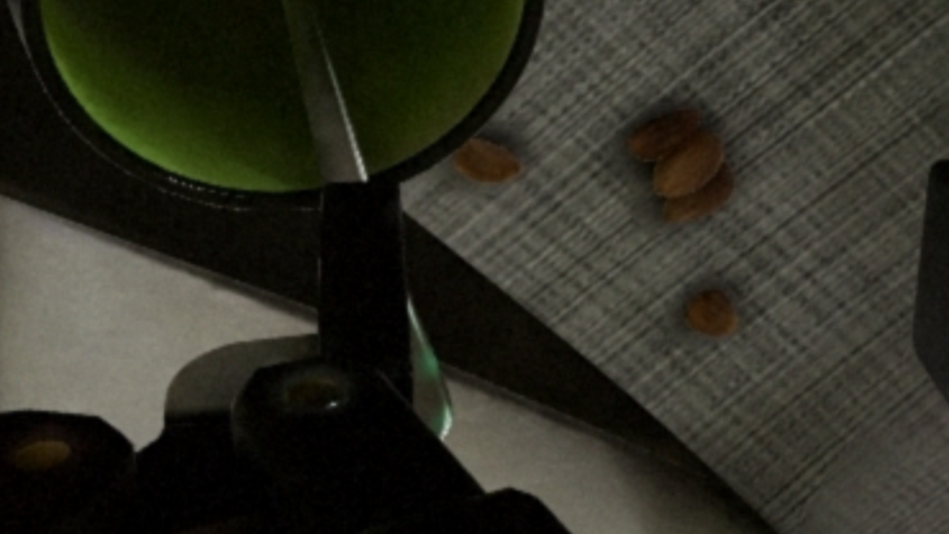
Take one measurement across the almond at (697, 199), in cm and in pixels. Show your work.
Actual size ≈ 2.3 cm
Edges: (667, 221), (735, 174)
Size in pixels = √((735 - 667)² + (221 - 174)²) = 83 px
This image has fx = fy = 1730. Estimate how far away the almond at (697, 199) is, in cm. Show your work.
Distance = focal length × actual size / size in pixels = 1730 × 2.3 / 83 = 47.9 cm
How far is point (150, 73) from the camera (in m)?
0.342
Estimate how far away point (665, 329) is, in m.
0.506
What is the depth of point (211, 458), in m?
0.124
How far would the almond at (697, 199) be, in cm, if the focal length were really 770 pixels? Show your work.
Distance = focal length × actual size / size in pixels = 770 × 2.3 / 83 = 21.3 cm
